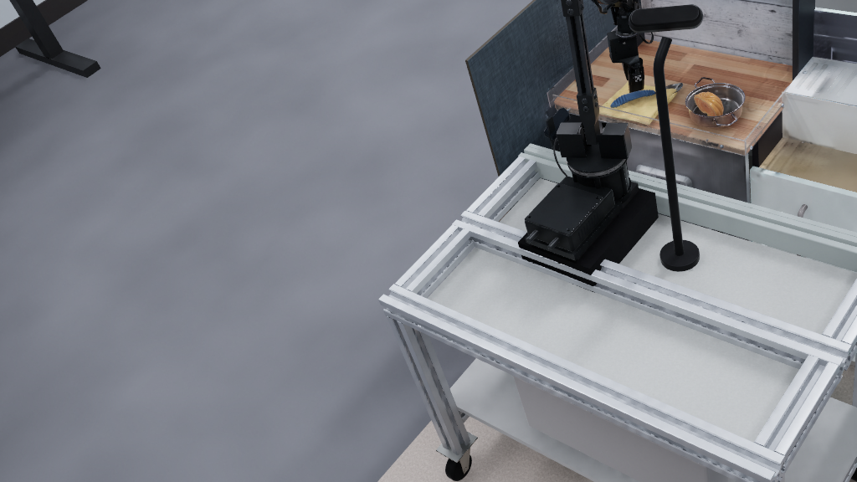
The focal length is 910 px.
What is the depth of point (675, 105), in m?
1.638
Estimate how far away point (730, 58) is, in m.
1.697
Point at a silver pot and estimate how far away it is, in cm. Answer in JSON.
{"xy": [735, 99], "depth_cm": 159.4}
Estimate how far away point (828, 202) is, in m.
1.512
